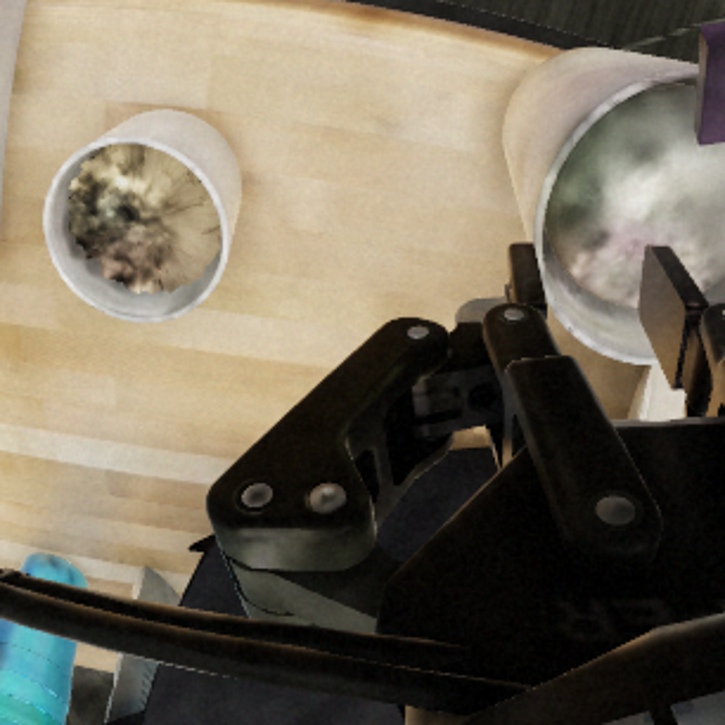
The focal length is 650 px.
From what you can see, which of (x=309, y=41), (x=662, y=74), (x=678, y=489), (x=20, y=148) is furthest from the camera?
(x=20, y=148)

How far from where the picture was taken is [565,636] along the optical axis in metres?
0.06

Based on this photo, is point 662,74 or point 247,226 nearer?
point 662,74

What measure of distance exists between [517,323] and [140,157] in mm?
196

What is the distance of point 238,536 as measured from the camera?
8.4 centimetres

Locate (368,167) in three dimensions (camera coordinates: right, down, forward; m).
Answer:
(0.001, -0.090, 0.291)

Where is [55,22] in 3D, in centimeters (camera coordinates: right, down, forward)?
(-14.9, -15.2, 25.1)

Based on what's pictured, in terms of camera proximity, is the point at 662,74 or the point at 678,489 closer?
the point at 678,489

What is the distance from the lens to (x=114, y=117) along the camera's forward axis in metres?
0.28

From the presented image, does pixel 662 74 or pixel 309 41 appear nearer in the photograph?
pixel 662 74

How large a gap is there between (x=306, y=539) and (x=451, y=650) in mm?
25

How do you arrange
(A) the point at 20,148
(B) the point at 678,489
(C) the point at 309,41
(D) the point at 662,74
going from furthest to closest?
(A) the point at 20,148 > (C) the point at 309,41 > (D) the point at 662,74 > (B) the point at 678,489

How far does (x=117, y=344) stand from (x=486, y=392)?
0.930 ft

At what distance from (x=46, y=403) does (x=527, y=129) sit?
1.070 ft

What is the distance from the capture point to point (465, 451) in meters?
0.38

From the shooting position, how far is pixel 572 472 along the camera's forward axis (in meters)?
0.08

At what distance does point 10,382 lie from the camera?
1.220 feet

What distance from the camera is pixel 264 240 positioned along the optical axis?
0.32 meters

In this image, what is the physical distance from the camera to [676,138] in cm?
17.7

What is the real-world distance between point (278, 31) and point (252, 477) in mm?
229

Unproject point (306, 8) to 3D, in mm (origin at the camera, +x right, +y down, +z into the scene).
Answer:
(-30, -153, 256)

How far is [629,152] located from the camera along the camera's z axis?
0.593ft

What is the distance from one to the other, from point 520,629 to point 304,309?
280 millimetres
